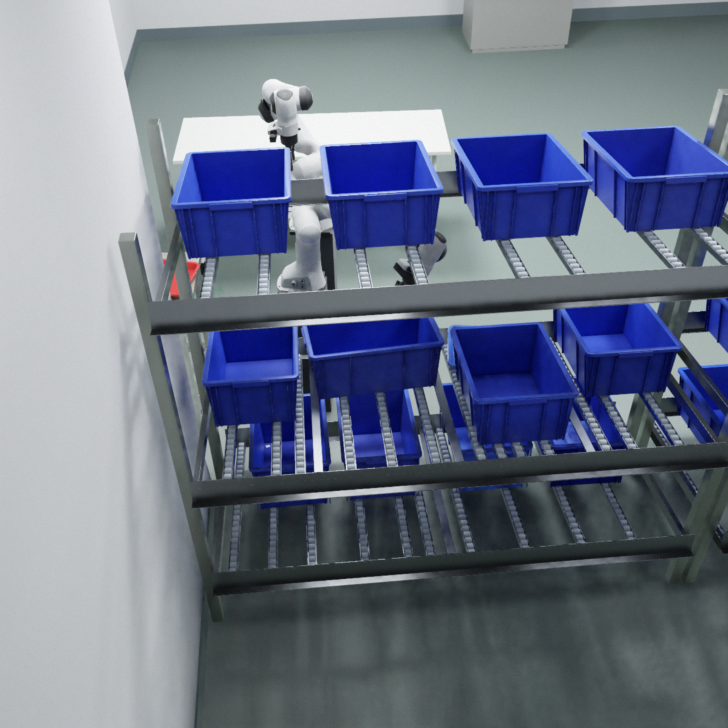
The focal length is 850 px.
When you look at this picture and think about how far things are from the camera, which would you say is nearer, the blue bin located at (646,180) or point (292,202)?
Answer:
blue bin located at (646,180)
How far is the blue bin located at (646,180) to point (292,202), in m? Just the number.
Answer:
1.26
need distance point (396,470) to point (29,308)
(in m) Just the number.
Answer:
1.55
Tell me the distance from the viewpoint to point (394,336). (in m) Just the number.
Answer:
3.63
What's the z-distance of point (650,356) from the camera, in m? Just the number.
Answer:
3.22
